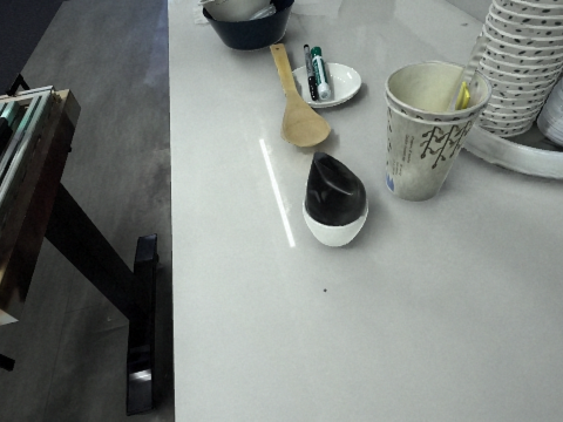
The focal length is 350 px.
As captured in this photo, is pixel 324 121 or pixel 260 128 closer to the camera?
pixel 324 121

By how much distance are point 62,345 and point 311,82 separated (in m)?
1.264

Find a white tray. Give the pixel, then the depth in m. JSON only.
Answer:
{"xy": [529, 154], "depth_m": 0.374}

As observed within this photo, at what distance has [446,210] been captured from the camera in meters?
0.371

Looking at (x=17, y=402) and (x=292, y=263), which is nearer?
(x=292, y=263)

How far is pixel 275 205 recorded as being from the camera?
402 millimetres

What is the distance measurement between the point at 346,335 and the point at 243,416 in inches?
4.05

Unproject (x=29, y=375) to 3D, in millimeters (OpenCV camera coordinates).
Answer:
(-843, 552, 1165)

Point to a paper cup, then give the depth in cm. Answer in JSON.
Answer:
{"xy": [434, 137], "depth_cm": 30.6}

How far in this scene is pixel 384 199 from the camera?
15.36 inches

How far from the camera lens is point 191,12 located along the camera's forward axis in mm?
850

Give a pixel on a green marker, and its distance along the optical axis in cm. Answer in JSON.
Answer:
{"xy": [324, 83], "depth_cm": 51.5}

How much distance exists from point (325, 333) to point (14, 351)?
1.407 metres

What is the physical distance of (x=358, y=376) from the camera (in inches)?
10.75

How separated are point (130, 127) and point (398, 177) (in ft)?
6.789

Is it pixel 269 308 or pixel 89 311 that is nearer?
pixel 269 308

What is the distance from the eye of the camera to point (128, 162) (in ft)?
6.146

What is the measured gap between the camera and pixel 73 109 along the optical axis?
877mm

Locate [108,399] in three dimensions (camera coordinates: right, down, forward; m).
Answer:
(-0.542, 0.590, 1.090)

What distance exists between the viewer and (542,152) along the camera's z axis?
1.207ft
